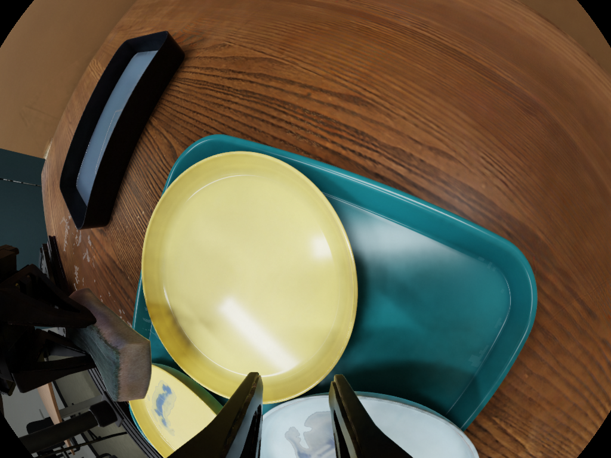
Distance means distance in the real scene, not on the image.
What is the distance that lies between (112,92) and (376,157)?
0.430m

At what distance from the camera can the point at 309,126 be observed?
17.1 centimetres

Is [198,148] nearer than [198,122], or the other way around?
[198,148]

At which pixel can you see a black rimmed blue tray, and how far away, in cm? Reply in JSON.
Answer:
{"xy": [105, 129], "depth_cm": 26.4}

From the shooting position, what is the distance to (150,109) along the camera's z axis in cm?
22.7

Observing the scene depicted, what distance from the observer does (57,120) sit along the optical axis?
43.2 cm

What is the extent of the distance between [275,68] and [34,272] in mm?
263

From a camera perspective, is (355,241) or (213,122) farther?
(213,122)

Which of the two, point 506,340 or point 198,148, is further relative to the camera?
point 198,148

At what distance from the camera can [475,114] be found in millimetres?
133

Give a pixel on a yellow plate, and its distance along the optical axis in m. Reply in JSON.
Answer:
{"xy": [222, 305], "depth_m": 0.176}

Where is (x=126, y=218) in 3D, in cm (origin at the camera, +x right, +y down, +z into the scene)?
(-21.2, -1.2, 23.5)

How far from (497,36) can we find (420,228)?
20.5 cm

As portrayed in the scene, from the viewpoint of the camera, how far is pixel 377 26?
0.518ft

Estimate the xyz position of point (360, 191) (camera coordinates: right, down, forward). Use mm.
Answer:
(33, -22, 143)

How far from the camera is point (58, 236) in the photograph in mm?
336

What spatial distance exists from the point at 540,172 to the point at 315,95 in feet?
0.596

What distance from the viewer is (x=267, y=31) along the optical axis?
19.2cm

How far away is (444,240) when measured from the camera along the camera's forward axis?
0.134 metres

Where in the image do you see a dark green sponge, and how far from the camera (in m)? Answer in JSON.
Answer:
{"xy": [123, 359], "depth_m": 0.100}
